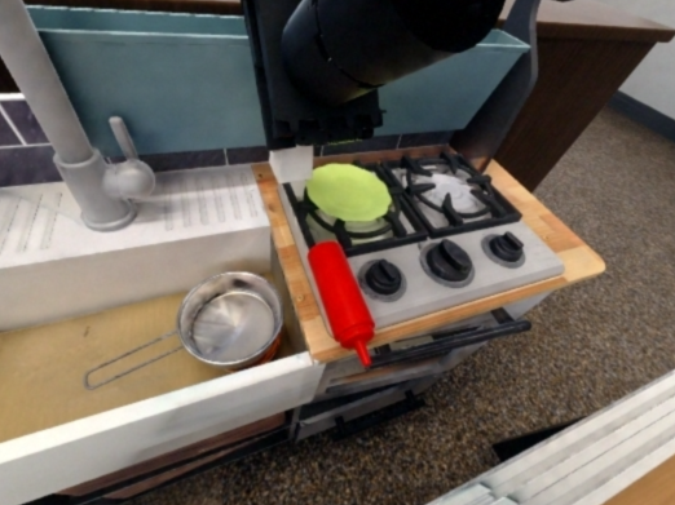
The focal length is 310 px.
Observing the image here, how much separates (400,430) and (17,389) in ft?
2.25

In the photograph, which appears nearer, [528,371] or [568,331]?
[528,371]

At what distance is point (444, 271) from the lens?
0.31 meters

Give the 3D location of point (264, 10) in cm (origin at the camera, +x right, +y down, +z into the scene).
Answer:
(-4.2, -13.6, 16.8)

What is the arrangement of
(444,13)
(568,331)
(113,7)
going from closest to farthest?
(444,13) < (113,7) < (568,331)

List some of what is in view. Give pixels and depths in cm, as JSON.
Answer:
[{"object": "tap lever", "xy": [142, 177], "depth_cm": 28.9}, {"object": "yellow-green plate", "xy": [336, 199], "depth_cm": 34.1}, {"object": "stove knob", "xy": [510, 248], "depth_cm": 34.4}, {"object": "oven door", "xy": [405, 390], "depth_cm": 63.9}, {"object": "red ketchup bottle", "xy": [347, 308], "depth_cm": 24.3}]

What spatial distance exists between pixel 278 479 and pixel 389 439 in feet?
0.83

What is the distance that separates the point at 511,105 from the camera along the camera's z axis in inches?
16.00

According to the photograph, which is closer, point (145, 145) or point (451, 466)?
point (145, 145)

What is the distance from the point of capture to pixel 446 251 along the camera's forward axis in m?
0.32

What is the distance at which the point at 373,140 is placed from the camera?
45.3 centimetres

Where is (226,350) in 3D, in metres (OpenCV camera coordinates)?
(-0.107, 0.094, 0.294)

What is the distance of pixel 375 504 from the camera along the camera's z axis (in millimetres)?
637

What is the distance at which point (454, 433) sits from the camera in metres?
0.74

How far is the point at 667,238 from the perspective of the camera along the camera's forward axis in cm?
136.8

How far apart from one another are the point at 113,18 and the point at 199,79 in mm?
79

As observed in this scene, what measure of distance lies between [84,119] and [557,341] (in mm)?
1178

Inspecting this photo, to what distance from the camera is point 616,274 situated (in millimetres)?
1175
